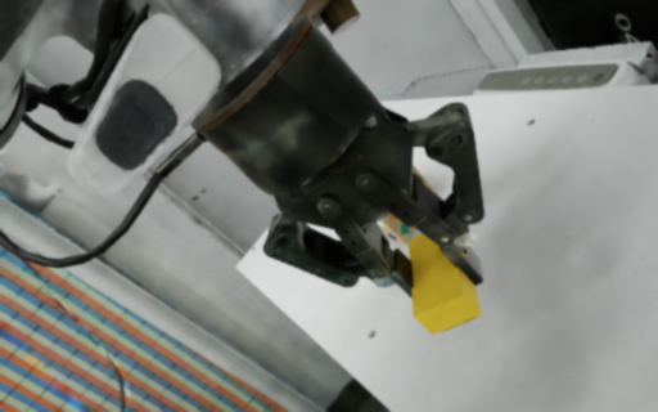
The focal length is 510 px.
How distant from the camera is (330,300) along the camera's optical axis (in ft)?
1.528

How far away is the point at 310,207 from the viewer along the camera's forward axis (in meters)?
0.274

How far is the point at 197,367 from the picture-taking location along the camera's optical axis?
112.9 centimetres

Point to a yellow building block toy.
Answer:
[433, 272]

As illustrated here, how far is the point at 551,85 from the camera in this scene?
1.080 metres

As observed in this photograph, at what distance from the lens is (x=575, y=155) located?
376mm

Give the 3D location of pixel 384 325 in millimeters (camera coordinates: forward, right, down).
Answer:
(395, 43, 92)

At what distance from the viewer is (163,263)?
1128 millimetres

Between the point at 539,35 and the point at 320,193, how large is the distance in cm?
135.5

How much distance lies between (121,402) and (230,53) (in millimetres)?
1077

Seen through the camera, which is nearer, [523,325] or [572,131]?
[523,325]

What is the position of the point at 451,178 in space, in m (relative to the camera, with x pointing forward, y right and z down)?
(0.463, 0.111, -0.025)

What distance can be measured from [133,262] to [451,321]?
3.124ft

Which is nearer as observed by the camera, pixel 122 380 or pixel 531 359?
pixel 531 359

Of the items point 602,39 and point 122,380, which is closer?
point 122,380

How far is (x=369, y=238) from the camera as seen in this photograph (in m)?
0.284

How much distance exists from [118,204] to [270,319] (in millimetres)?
454

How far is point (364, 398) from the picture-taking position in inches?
56.07
